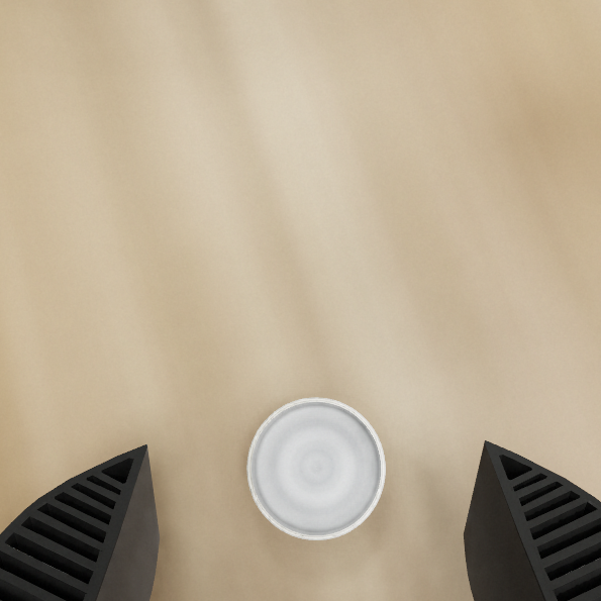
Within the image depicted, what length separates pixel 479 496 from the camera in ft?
0.38

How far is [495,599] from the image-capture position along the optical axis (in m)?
0.11

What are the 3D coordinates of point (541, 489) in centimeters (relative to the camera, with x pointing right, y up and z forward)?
(3.6, -2.8, 10.4)

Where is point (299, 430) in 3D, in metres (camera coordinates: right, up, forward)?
(0.000, -0.032, 0.171)

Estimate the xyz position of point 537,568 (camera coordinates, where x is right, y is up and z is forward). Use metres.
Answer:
(0.032, -0.036, 0.092)

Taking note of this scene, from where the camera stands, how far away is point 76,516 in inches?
3.95

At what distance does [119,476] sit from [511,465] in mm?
62

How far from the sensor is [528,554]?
0.09 m

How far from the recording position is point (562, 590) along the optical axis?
9.1 centimetres

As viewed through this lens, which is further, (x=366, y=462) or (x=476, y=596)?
(x=366, y=462)

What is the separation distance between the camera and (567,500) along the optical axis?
10.5cm

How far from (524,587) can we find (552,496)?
0.01 metres

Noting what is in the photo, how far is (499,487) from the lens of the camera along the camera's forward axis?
4.11 inches

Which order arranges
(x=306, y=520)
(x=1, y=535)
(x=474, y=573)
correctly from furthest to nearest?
(x=306, y=520) → (x=474, y=573) → (x=1, y=535)

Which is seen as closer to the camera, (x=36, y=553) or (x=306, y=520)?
(x=36, y=553)

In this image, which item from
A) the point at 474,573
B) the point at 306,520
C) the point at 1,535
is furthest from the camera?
the point at 306,520

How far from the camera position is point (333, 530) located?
0.537 ft

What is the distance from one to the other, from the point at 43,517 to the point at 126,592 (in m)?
0.02

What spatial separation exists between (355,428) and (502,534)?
0.229ft

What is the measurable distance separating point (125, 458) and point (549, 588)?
0.07 metres

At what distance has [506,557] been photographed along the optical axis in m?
0.10

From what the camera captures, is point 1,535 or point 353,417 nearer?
point 1,535
